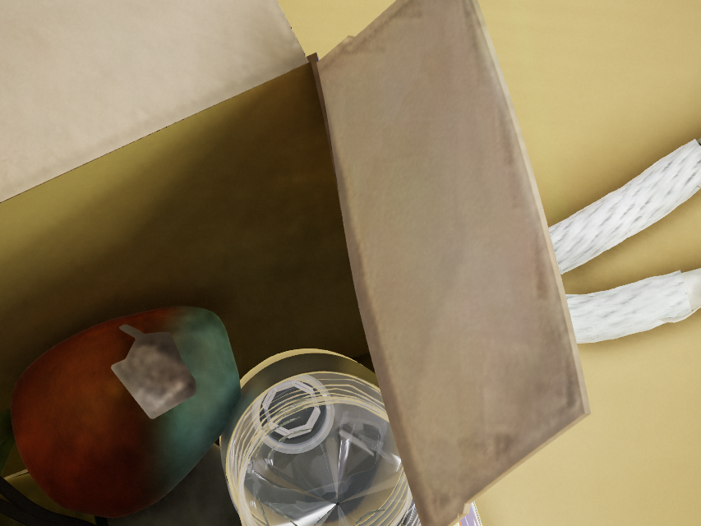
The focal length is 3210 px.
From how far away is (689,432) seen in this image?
117.0cm

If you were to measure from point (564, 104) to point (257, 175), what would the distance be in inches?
8.55

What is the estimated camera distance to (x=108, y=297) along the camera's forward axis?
42.67 inches

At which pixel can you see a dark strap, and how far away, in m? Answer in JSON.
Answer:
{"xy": [25, 509], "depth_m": 1.093}

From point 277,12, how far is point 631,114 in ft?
0.862

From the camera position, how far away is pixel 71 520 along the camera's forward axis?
3.590 feet

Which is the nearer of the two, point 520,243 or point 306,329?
point 520,243

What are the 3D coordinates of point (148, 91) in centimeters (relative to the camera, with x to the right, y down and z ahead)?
(-6.2, -5.3, 99.3)

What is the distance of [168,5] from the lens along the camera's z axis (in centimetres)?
99.0

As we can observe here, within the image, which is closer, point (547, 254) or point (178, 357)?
point (547, 254)

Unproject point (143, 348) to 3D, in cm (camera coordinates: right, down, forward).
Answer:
(-6.8, 2.8, 105.5)

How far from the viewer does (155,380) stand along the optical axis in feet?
3.446

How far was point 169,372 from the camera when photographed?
3.448ft

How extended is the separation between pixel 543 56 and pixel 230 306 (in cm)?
18.7

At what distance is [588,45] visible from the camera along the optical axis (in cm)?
123.2

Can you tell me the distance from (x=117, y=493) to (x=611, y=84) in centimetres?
27.2

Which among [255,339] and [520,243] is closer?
[520,243]

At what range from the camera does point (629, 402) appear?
3.867 feet

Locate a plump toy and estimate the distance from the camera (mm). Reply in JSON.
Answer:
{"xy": [106, 404], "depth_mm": 1068}
